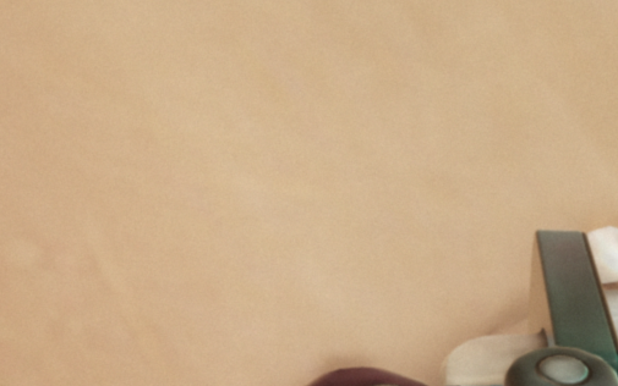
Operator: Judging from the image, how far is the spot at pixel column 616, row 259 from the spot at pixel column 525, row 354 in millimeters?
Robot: It comes to 86 mm.
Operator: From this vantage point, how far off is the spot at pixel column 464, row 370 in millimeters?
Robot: It's roughly 136 mm from the lens.
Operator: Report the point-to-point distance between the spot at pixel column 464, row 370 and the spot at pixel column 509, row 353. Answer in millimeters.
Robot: I get 6 mm.
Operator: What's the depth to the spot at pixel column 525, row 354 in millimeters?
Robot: Approximately 126 mm.
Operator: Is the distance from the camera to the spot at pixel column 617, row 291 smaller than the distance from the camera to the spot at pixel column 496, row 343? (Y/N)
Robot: N
